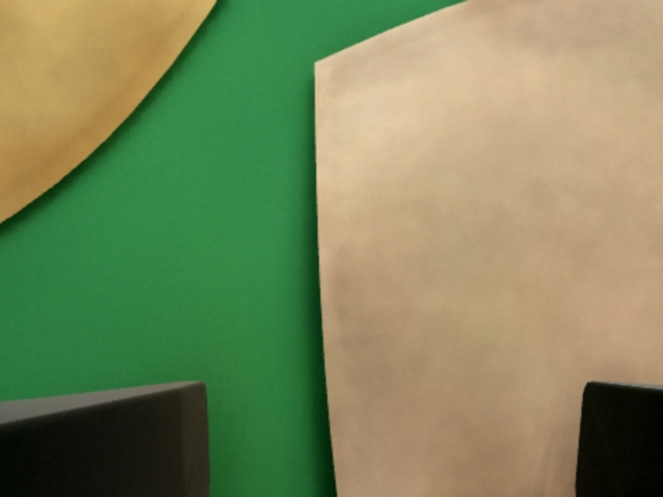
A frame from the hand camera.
Depth estimate for point 25,118, please. Report lengths in inches.
About 4.7 inches
depth of point 495,102
Report lengths in inches.
About 4.7 inches
How far into the scene is point 35,228, counting from the camera in inches?
About 4.7 inches
Tell me the distance between the camera and point 326,91. Report lengths in inches.
About 4.8 inches
How far away does point 339,83 sit from the point where this was shot in inches?
About 4.8 inches
Depth reading at point 57,275 in inches?
About 4.6 inches
